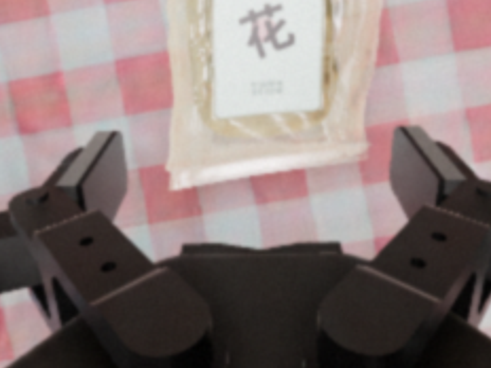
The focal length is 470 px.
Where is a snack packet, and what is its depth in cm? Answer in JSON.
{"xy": [288, 56], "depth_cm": 20.1}
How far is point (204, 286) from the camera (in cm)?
8.1
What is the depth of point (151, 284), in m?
0.07
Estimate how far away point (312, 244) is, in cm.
9.2
